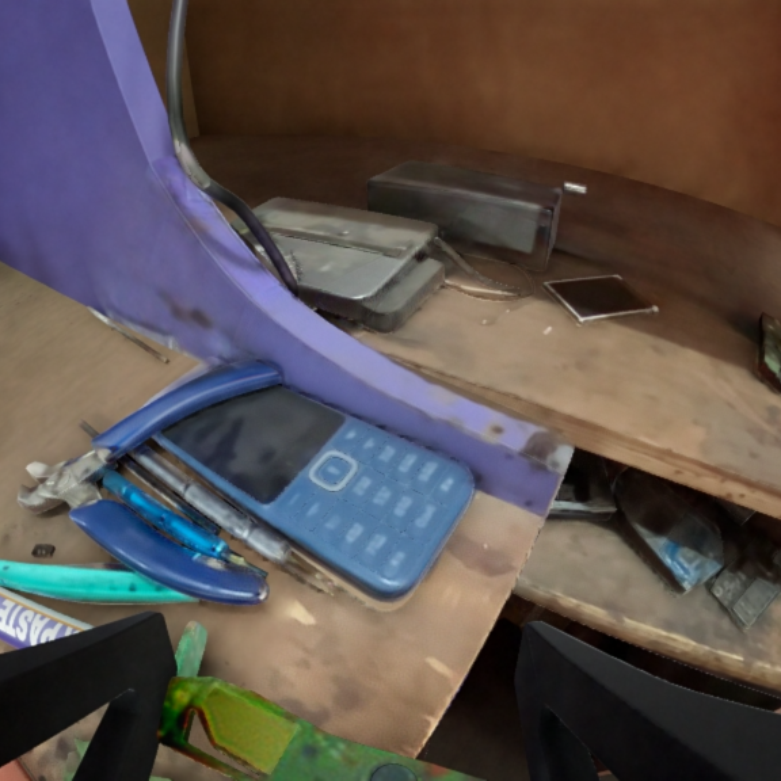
Operator: How far forward must the end effector still travel before its fingertips come level with the blue screwdriver @ (140, 502)? I need it in centimetres. Just the number.
Robot: 8.6
Operator: How far would the fingers have to move in a straight line to touch the blue pliers @ (75, 476)? I need it in centimetres. Just the number.
Robot: 14.6
Operator: What's the approach-axis offset to the blue feature phone @ (317, 482) from the fingertips? I need it in centimetres. Just the number.
Robot: 8.9
Operator: Measure the sideways offset of the blue feature phone @ (317, 482) from the jaws. I need it in centimetres. Just the number. Count right as positive.
Robot: -1.5
Operator: am i left of the blue screwdriver @ (140, 502)
Answer yes or no.
Robot: No.
